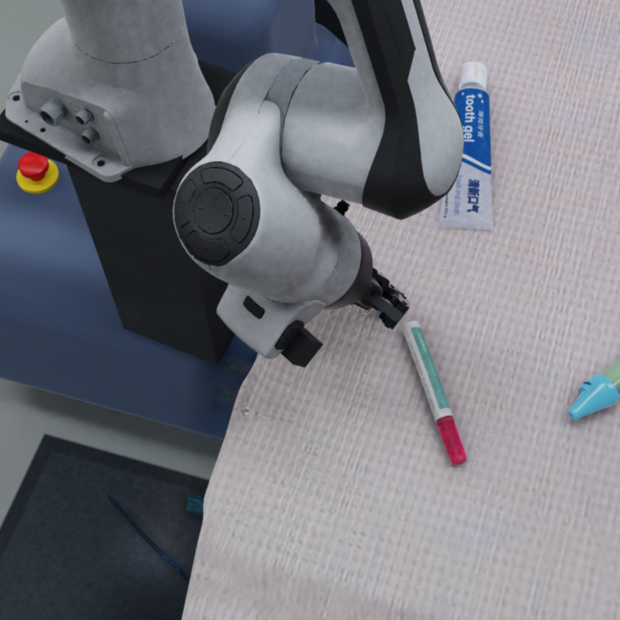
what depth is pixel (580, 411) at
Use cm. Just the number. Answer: 104.9
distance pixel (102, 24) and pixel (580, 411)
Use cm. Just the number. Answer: 55.0
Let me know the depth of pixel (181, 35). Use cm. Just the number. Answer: 113.0
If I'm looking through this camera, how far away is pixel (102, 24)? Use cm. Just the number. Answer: 106.4
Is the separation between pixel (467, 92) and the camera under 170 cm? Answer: yes
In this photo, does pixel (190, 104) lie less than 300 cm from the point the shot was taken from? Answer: yes
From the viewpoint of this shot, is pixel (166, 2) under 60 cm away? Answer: no
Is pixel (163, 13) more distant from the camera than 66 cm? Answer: yes
